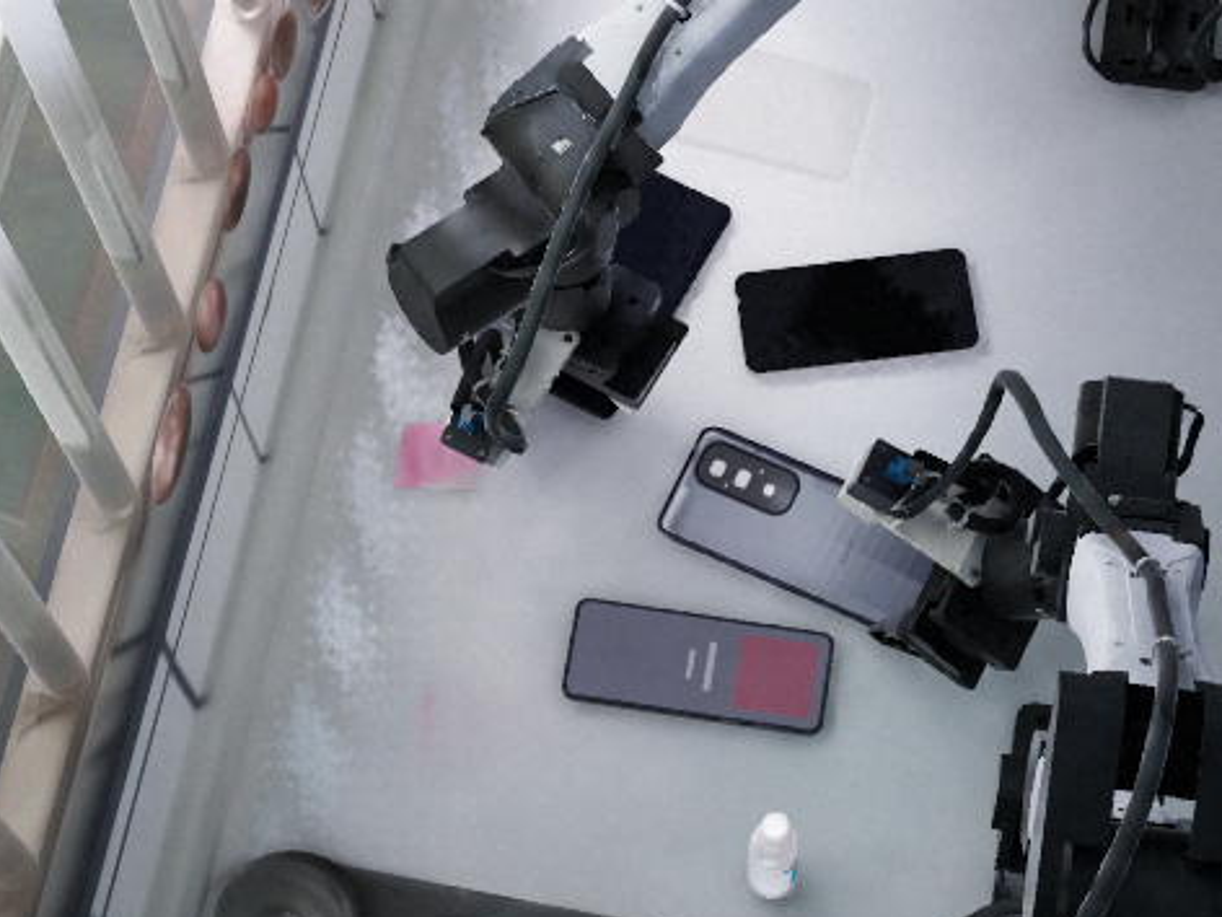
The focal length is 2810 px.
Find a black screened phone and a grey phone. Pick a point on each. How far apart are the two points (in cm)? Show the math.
Black screened phone: at (775, 301), depth ≈ 173.8 cm
Grey phone: at (645, 654), depth ≈ 166.8 cm
Offset across the image ≈ 23.2 cm
Depth offset = 173.8 − 166.8 = 7.0 cm
Distance = √(offset across the image² + depth offset²) = √(23.2² + 7.0²) = 24.2 cm
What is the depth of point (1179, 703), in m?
1.253
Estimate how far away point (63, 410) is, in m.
1.339
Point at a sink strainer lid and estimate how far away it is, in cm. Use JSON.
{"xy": [309, 900], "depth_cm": 162.9}
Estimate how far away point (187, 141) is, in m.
1.503
